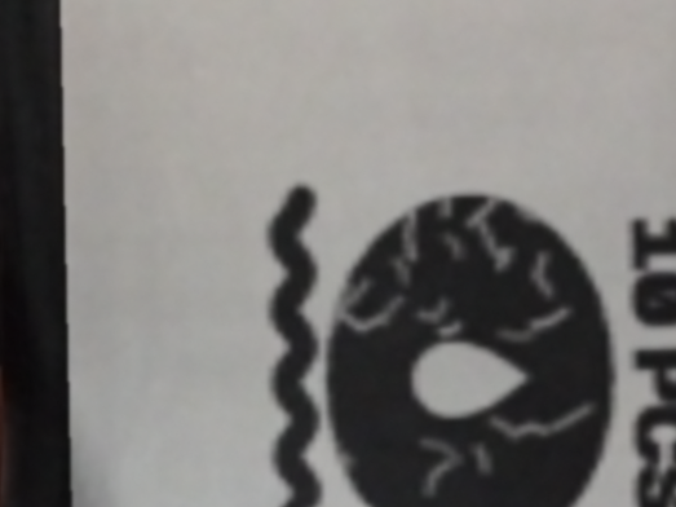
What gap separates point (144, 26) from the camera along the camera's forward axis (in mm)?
73

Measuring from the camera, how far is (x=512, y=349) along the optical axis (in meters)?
0.069

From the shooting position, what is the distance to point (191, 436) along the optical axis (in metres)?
0.072

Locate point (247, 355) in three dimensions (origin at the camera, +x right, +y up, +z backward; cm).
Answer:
(-0.6, -0.6, -7.1)

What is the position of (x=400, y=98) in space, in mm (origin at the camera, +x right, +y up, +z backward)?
(4, 10, -70)

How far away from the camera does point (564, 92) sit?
2.71 inches

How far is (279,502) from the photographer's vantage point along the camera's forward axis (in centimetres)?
7.1

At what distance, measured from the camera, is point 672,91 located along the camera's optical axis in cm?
6.8

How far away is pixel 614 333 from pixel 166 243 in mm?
29

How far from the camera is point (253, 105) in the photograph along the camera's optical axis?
71 mm

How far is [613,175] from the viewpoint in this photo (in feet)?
0.224

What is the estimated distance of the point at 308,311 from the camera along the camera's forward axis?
2.78 inches

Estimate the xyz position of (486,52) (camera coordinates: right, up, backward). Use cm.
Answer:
(0.9, 1.3, -6.9)
